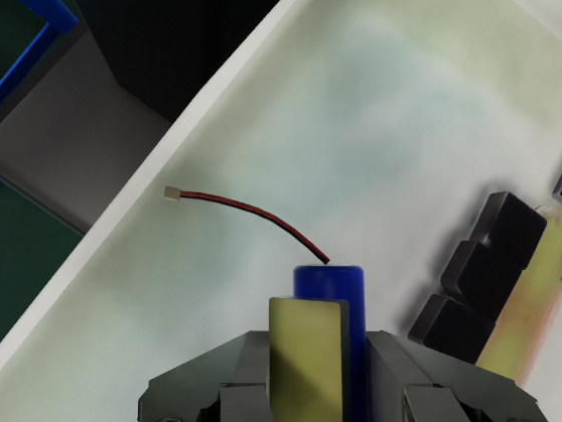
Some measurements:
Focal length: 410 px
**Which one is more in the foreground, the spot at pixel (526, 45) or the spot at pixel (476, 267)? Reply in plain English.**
The spot at pixel (476, 267).

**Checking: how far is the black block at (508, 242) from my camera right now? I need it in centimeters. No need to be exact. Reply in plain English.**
The depth is 17cm.

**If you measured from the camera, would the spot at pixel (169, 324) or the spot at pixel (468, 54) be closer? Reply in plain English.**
The spot at pixel (169, 324) sits closer.

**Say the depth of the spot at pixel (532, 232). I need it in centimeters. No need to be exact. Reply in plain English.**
About 17cm.

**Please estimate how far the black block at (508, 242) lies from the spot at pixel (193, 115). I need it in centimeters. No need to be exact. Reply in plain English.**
About 14cm apart.

